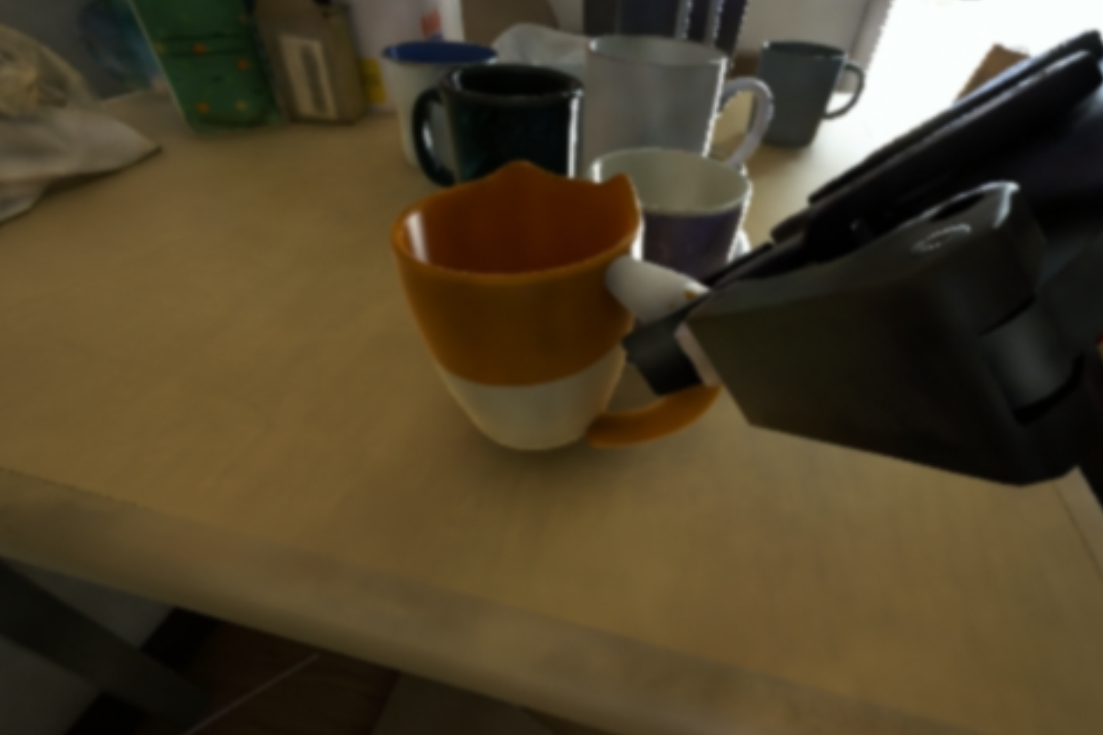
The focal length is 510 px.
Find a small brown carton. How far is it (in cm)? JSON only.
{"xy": [307, 45], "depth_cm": 49.4}
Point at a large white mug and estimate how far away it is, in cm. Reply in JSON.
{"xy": [649, 76], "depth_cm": 28.8}
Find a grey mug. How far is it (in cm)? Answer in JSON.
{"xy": [806, 94], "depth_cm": 52.8}
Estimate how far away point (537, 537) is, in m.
0.201
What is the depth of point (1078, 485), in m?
0.235
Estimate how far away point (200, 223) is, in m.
0.371
